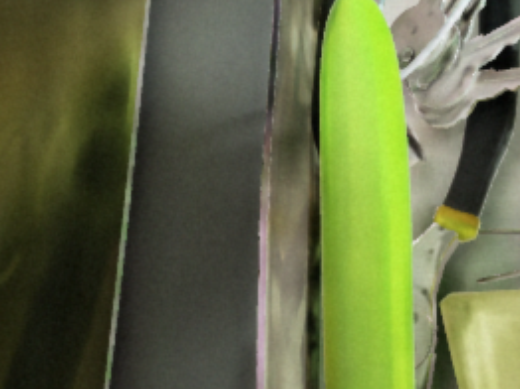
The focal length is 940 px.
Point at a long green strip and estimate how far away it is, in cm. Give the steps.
Location: (348, 54)
Edge pixels: (321, 265), (412, 263)
Apparent span = sqrt((412 - 321)^2 + (265 - 263)^2) = 91 px
Real span: about 1.9 cm
Distance from the camera = focal length * real span / apparent span = 940 * 1.9 / 91 = 19.6 cm
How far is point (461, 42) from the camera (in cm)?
27.1
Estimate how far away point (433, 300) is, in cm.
26.7
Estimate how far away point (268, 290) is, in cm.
24.3
